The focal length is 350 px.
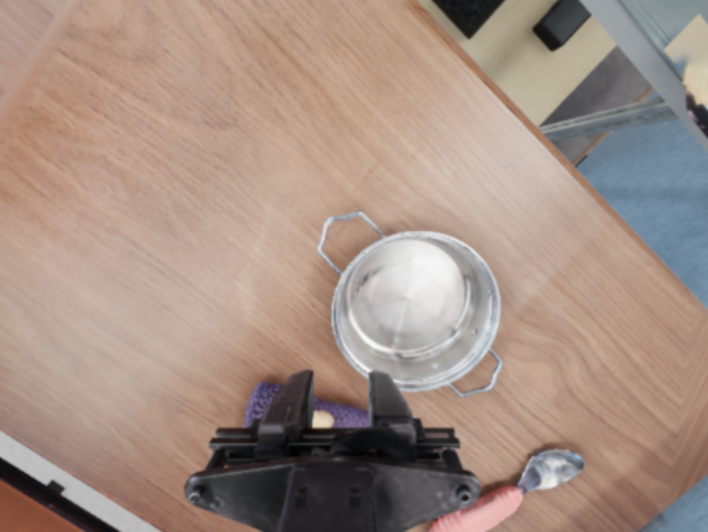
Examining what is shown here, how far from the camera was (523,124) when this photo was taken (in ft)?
0.690

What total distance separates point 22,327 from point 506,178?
0.333 m

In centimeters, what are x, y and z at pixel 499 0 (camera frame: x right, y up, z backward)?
(21.0, 38.5, -48.2)

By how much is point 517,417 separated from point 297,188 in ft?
0.748

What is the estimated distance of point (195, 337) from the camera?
9.41 inches

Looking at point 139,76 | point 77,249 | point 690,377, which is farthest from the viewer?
point 690,377

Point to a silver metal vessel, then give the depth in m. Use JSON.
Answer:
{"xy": [427, 335], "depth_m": 0.241}

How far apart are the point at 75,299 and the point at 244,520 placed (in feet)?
0.629

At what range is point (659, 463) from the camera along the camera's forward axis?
0.274m

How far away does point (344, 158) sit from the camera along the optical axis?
0.213m

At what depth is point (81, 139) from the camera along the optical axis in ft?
0.676

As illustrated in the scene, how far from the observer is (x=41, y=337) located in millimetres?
236

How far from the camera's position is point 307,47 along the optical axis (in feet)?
0.645

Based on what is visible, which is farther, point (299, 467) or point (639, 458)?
point (639, 458)

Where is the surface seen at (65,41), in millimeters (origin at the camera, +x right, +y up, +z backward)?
(-166, 130, -193)

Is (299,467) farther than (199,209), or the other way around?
(199,209)

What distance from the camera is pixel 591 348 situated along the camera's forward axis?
0.249 meters

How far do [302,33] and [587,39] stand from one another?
2.278ft

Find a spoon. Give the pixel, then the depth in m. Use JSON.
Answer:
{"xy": [540, 475], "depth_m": 0.270}
